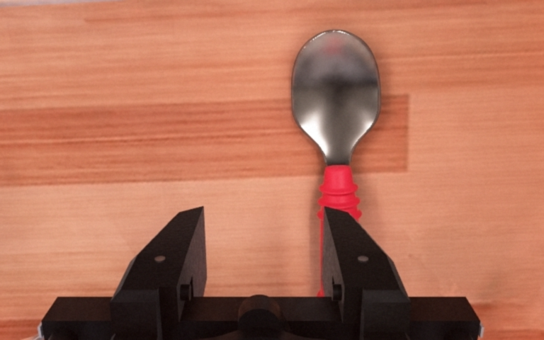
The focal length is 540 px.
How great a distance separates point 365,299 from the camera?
0.384 feet

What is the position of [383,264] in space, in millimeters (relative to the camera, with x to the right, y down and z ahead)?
(26, 22, 129)

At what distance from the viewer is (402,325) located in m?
0.118

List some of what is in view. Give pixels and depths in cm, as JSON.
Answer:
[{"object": "spoon", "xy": [329, 117], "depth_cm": 21.5}]

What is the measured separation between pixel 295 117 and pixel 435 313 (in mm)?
107

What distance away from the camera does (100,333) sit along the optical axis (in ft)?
0.408

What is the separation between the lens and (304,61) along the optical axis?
0.672 ft

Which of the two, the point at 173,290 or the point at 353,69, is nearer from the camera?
the point at 173,290

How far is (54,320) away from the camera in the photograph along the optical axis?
124 mm

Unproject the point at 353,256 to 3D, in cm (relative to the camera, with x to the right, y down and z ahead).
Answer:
(2.0, 2.1, 13.2)

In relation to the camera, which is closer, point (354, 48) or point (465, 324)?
point (465, 324)

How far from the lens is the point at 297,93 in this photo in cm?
21.2

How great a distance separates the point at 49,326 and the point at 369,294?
7.3 cm

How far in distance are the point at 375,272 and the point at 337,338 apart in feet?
0.058

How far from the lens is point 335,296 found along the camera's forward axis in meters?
0.124

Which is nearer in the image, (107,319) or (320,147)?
(107,319)

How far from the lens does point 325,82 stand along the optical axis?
212mm
